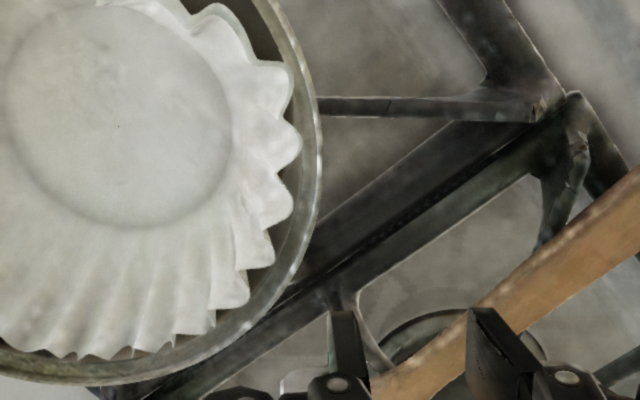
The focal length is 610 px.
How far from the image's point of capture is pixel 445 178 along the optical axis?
0.833 ft

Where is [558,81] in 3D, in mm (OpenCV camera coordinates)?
(96, -48, 247)

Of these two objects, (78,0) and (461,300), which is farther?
(461,300)

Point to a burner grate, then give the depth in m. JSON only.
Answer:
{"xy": [503, 89], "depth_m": 0.237}

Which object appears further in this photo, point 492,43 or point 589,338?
point 589,338

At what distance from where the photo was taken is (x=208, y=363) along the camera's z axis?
0.30m

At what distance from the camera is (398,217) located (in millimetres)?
262

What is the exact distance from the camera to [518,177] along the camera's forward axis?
0.828ft

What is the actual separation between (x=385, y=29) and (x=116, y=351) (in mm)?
170

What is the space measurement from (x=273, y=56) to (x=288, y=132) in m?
0.05

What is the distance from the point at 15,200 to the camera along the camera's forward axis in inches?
8.96

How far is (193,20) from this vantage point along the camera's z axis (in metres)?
0.15

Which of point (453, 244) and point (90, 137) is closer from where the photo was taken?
point (90, 137)

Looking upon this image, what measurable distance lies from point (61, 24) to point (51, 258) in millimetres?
84

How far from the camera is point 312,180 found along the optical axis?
6.95 inches

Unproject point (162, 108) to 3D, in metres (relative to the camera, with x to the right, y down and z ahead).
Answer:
(-0.056, -0.032, 0.217)

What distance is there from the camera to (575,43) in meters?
0.24

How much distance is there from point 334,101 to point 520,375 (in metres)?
0.12
